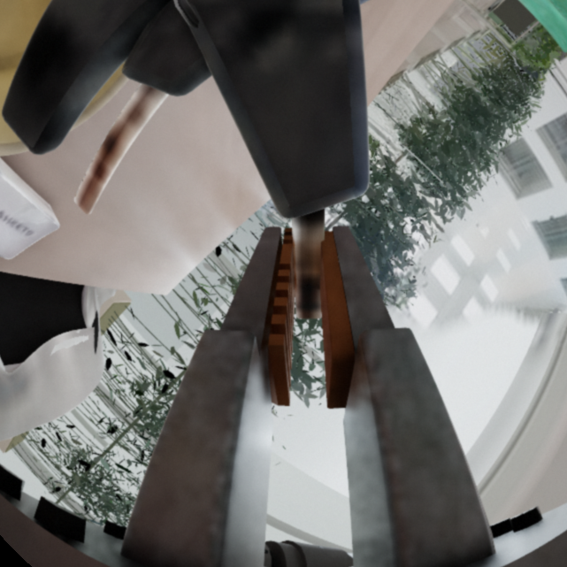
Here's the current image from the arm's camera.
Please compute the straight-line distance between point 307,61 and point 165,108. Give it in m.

0.254 metres

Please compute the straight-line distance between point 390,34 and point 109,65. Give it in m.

0.617 metres

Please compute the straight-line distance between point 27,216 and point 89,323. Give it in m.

0.383 metres

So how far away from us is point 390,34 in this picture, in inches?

14.9 inches

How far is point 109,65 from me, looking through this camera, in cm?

3.9 centimetres

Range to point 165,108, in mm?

218 millimetres

